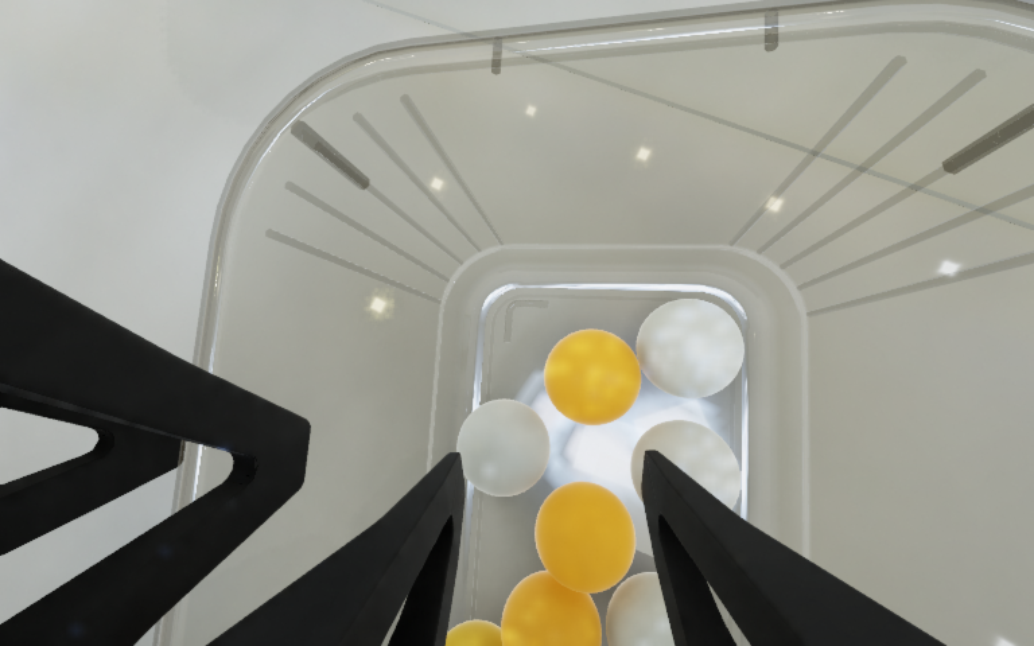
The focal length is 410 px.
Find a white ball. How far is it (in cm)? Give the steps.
Location: (680, 338)
Endpoints: (690, 298), (690, 398)
Apparent size = 398 - 298 = 100 px
Physical size ≈ 3.9 cm
Depth = focal length × physical size / apparent size = 410 × 3.9 / 100 = 16.0 cm
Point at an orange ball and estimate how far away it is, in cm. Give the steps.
Location: (599, 539)
Endpoints: (534, 536), (635, 536)
Apparent size = 635 - 534 = 101 px
Physical size ≈ 3.9 cm
Depth = focal length × physical size / apparent size = 410 × 3.9 / 101 = 15.8 cm
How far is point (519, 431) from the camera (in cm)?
16.2
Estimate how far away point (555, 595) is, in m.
0.16
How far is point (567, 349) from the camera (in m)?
0.16
